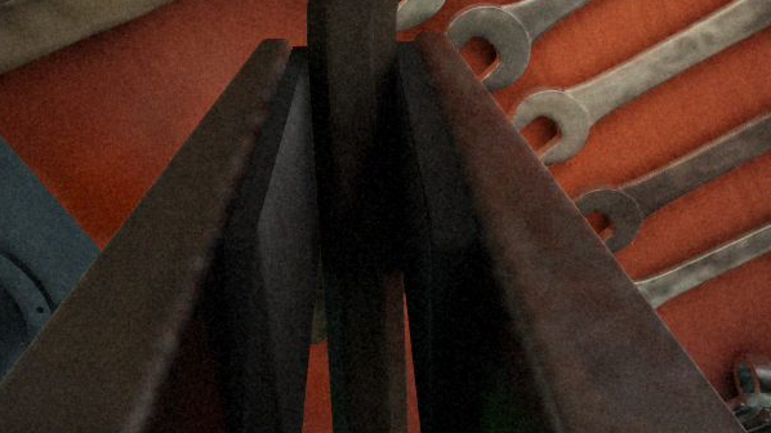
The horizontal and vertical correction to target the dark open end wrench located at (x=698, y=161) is 125 mm to the right and 64 mm down.
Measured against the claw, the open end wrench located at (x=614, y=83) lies right.
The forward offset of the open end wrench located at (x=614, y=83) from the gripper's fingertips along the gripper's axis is 133 mm.
